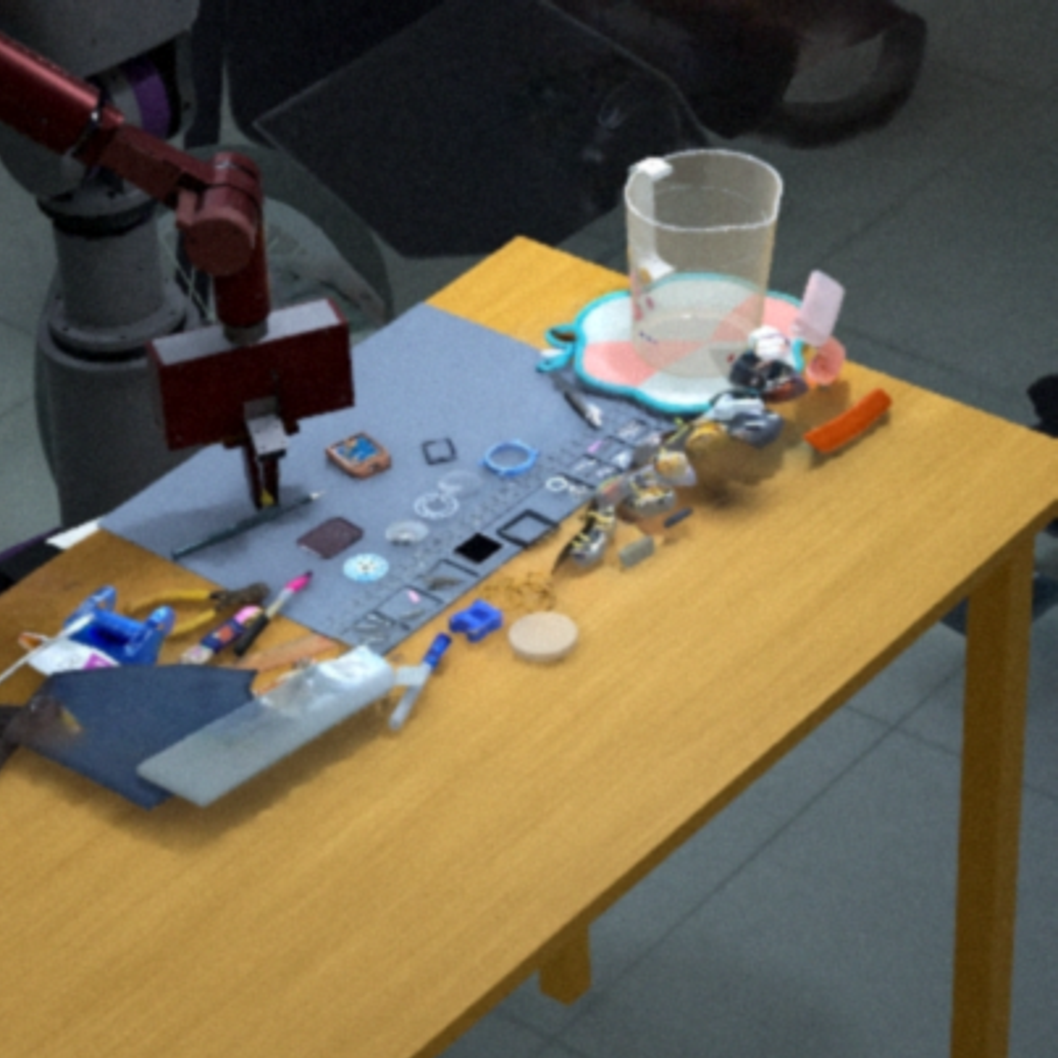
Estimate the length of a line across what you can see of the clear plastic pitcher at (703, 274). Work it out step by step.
True span ≈ 19.6 cm
Edges: (703, 150), (703, 377)
Span in pixels = 377 - 150 = 227 px
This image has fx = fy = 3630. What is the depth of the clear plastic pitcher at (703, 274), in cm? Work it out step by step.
Depth = focal length · true span / span in pixels = 3630 · 19.6 / 227 = 313.4 cm
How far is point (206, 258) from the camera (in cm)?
279.9
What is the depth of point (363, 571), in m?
2.956
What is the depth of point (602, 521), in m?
2.948
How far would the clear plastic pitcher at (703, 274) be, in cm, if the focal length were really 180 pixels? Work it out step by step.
Depth = focal length · true span / span in pixels = 180 · 19.6 / 227 = 15.5 cm
